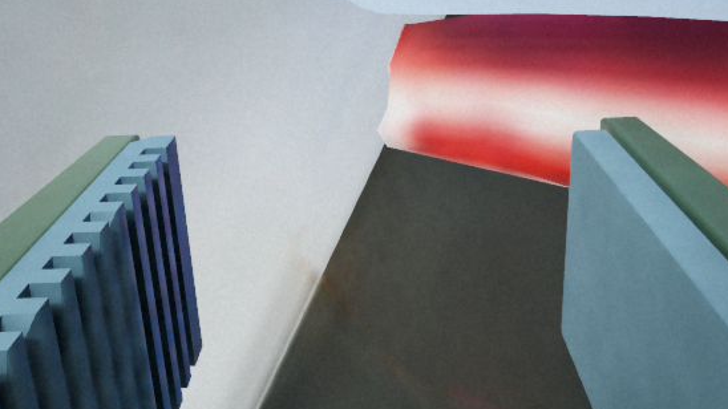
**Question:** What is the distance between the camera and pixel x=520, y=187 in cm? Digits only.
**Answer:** 20.7

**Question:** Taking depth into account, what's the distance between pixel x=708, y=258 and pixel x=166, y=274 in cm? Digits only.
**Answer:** 4.8

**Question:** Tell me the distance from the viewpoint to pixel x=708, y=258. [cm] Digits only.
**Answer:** 5.2

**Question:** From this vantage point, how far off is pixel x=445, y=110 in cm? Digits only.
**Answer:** 12.6

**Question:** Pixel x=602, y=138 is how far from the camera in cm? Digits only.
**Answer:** 7.6

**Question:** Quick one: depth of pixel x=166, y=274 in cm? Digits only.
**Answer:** 7.7

